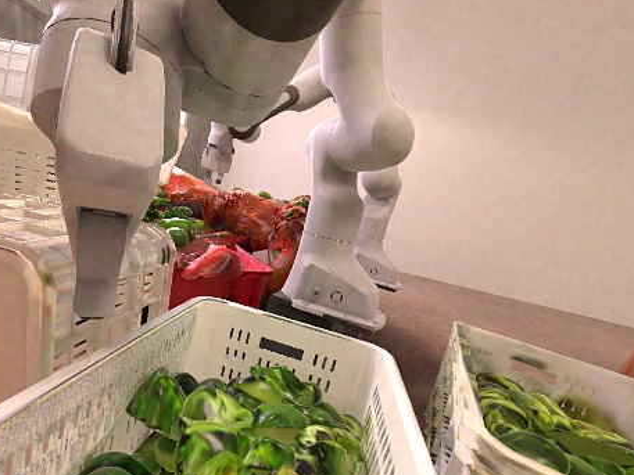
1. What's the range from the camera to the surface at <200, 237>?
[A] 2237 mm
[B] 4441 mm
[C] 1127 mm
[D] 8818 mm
C
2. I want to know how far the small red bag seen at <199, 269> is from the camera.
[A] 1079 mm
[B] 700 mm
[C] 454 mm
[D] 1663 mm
B
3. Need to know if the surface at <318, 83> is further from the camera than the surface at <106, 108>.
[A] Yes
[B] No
A
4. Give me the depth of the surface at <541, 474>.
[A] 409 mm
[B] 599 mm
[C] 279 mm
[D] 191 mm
C
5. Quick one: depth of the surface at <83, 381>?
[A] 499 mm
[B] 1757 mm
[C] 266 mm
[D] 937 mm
C
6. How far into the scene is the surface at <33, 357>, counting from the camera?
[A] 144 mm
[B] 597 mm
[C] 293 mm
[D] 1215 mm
C
